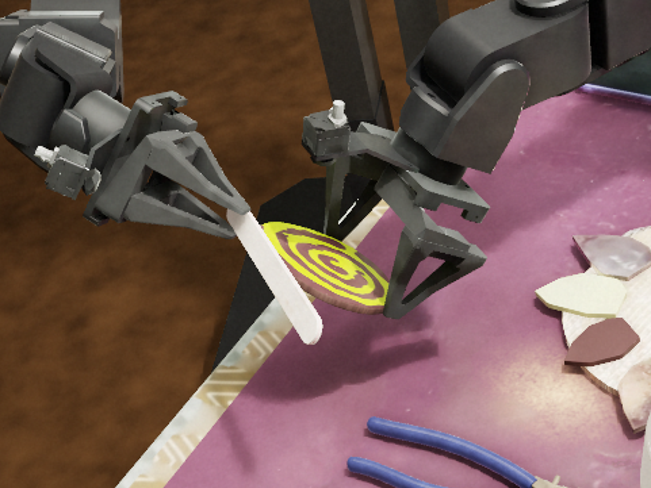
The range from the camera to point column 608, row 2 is 90 centimeters.
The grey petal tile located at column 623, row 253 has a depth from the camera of 103 centimeters.
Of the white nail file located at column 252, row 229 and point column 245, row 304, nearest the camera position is the white nail file located at column 252, row 229.
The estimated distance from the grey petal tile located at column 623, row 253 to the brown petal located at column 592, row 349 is 11 centimeters.
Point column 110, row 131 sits 94 centimeters from the camera.
